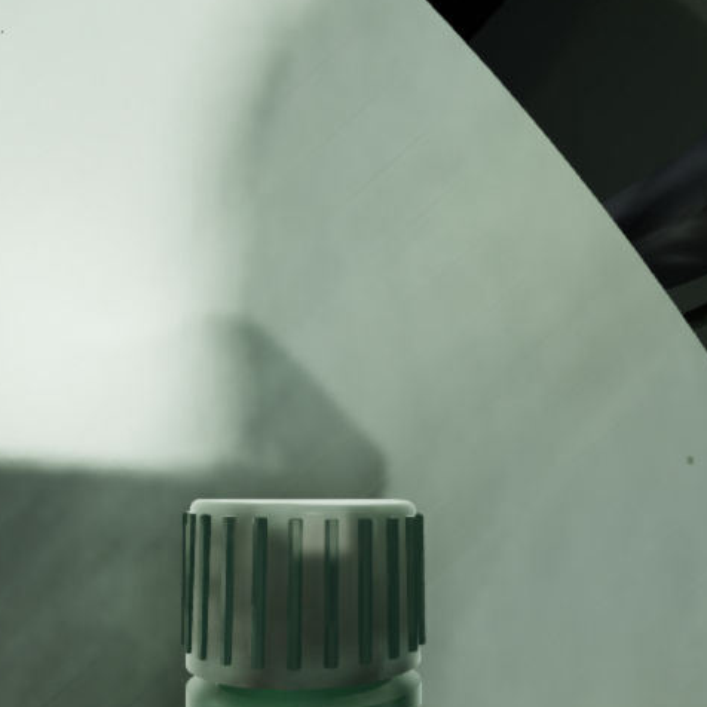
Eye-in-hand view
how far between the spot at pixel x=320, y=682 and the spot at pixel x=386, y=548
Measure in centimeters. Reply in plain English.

It's about 1.7 cm.

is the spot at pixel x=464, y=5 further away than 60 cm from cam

no

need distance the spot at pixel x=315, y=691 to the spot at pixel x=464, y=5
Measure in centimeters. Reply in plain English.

Around 32.5 cm.

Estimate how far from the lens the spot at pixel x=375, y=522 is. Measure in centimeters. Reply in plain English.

It's roughly 10.2 cm from the lens.

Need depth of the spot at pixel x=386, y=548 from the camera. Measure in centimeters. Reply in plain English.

Roughly 10.2 cm.

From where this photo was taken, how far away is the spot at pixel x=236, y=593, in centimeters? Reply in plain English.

I'd say 9.9 cm.

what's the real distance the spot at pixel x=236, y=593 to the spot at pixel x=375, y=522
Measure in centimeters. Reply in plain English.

Looks like 1.8 cm.

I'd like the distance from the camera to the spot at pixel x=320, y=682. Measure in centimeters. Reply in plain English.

Maybe 9.6 cm.

